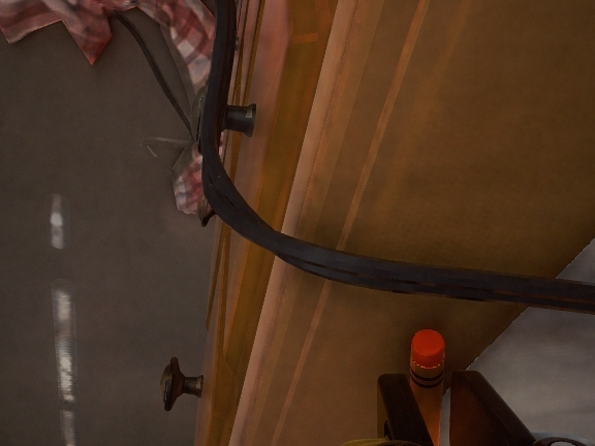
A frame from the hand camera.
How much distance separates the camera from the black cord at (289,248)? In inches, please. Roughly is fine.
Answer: Roughly 5 inches
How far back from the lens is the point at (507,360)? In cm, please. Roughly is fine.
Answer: Roughly 17 centimeters
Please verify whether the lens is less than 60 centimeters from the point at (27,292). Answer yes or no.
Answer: No
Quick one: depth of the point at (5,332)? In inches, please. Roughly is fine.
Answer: Roughly 52 inches
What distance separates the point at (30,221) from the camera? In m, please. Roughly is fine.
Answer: Roughly 1.12 meters
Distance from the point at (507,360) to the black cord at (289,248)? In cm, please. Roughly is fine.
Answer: Roughly 7 centimeters
